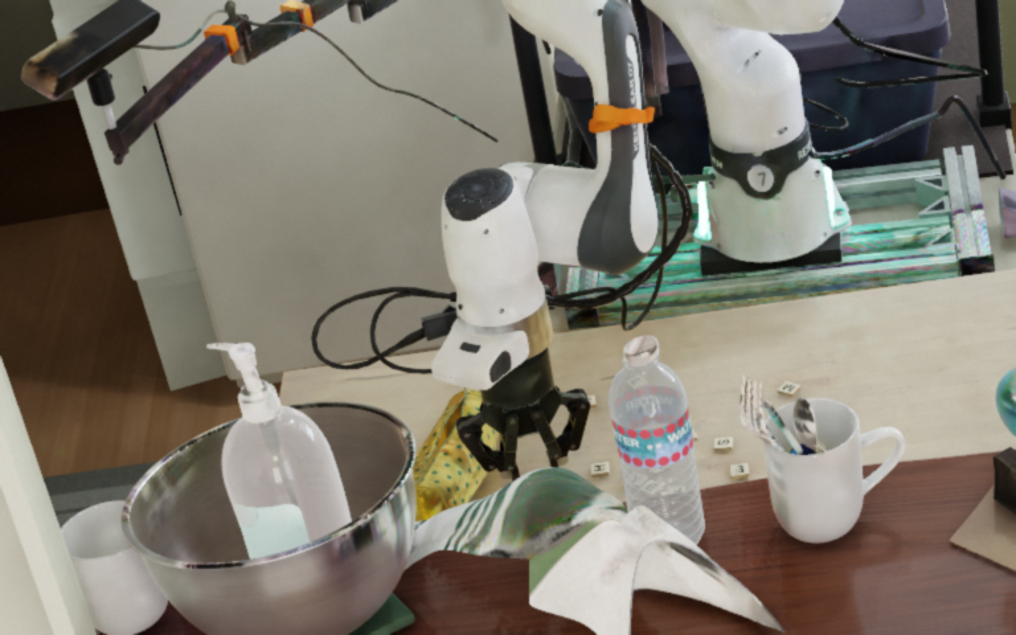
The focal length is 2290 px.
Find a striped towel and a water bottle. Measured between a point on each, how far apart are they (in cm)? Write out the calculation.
Striped towel: pixel (564, 517), depth ≈ 187.2 cm
Water bottle: pixel (654, 475), depth ≈ 193.1 cm
Offset in the image plane ≈ 8.3 cm
Depth offset = 193.1 − 187.2 = 5.9 cm
Distance = √(offset in the image plane² + depth offset²) = √(8.3² + 5.9²) = 10.2 cm
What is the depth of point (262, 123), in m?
3.986
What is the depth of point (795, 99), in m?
2.613
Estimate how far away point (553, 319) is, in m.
2.767
